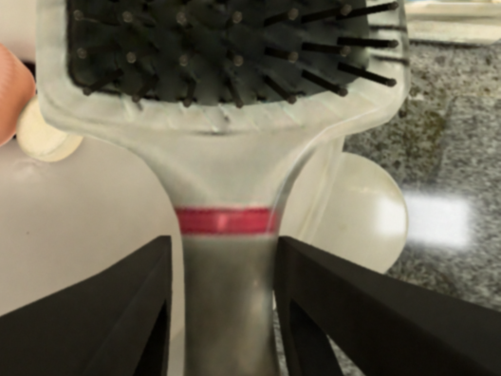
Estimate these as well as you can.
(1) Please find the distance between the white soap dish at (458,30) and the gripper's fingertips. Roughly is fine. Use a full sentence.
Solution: The straight-line distance between the gripper tips and the white soap dish at (458,30) is 25 centimeters.
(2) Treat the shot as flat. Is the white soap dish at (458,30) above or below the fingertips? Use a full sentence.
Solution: In the shot, the white soap dish at (458,30) is above the fingertips.
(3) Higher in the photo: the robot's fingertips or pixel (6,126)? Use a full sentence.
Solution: In the photo, pixel (6,126) appears higher than the robot's fingertips.
